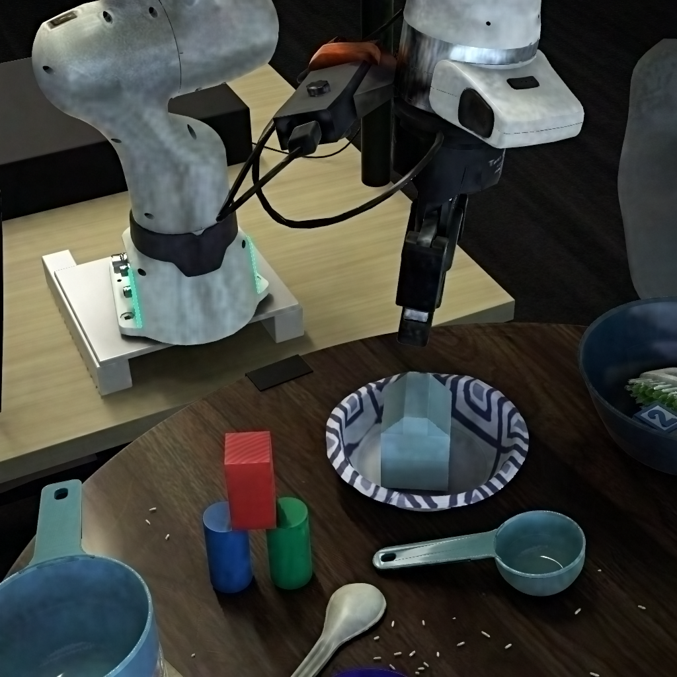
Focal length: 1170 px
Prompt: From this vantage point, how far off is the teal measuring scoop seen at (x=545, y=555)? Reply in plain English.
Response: It's 81.5 centimetres away.

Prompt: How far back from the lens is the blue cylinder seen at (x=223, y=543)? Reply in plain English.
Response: It's about 77.0 centimetres away.

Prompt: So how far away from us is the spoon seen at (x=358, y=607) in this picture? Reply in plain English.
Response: 77.3 centimetres, roughly.

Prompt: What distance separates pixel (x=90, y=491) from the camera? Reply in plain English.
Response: About 88.2 centimetres from the camera.

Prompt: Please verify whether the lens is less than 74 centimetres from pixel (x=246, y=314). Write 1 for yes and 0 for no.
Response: 0

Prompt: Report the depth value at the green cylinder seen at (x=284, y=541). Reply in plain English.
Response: That's 77.3 centimetres.

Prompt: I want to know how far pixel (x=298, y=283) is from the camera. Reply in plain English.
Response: 153.4 centimetres, roughly.

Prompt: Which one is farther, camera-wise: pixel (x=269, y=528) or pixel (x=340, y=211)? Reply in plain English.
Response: Pixel (x=340, y=211) is the more distant one.

